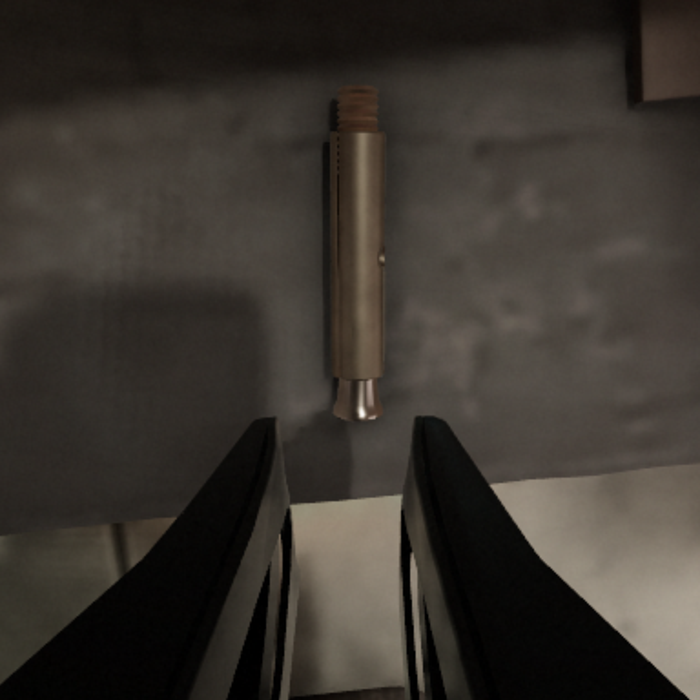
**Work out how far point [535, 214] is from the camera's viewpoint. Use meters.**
Close to 0.137 m.

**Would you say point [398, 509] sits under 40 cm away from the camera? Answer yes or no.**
yes

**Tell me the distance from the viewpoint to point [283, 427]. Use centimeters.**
Looks like 14.7 cm.

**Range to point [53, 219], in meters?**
Somewhere near 0.137 m.

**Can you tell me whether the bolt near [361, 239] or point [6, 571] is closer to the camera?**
That's the bolt near [361, 239].

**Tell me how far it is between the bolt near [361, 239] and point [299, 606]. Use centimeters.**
Somewhere around 15.6 cm.

